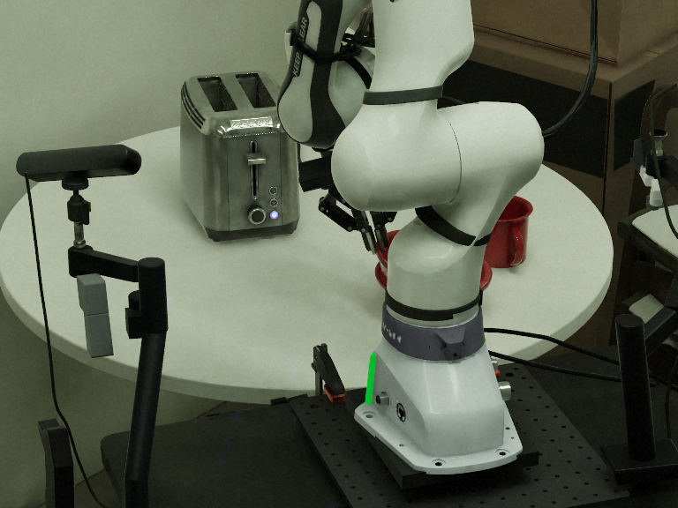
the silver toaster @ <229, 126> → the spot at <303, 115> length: 0.44 m
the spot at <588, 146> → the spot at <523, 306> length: 0.84 m
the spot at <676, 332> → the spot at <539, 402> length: 0.88 m
